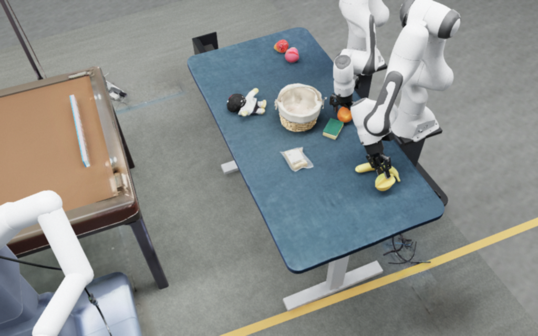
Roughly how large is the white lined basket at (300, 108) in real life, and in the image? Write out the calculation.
True size: about 20.5 cm
Edges: (277, 96), (317, 117)
Apparent size = sqrt((317 - 277)^2 + (117 - 96)^2) = 45 px
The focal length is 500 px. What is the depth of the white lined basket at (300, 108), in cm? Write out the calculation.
Distance from the camera = focal length * true size / apparent size = 500 * 20.5 / 45 = 227.8 cm
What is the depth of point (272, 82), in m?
2.573
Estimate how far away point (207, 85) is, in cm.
257.0
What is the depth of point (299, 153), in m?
2.219
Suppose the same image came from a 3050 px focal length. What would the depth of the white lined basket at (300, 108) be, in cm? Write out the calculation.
Distance from the camera = focal length * true size / apparent size = 3050 * 20.5 / 45 = 1389.4 cm
